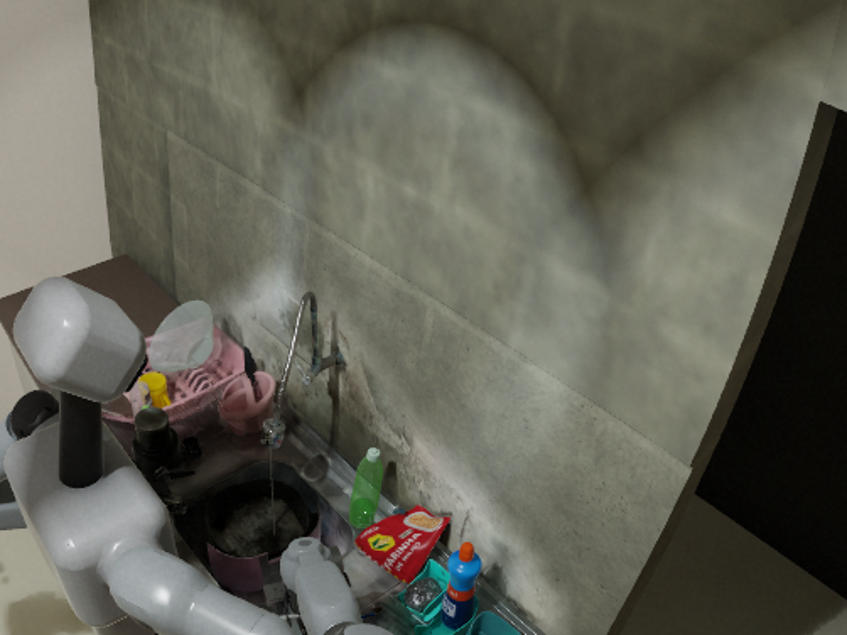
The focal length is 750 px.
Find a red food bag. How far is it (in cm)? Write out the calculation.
Position in the image: (387, 537)
Endpoints: (380, 565), (419, 505)
Apparent span = sqrt((419 - 380)^2 + (565 - 505)^2) = 72 px
Actual span ≈ 16.2 cm
Depth = focal length * actual span / apparent span = 750 * 16.2 / 72 = 168.8 cm
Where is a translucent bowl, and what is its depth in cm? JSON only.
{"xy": [172, 343], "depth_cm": 199.4}
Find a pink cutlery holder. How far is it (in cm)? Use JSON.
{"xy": [233, 396], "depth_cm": 192.0}
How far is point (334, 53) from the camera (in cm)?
138.8
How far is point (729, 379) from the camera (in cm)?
95.8
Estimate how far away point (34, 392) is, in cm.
125.8
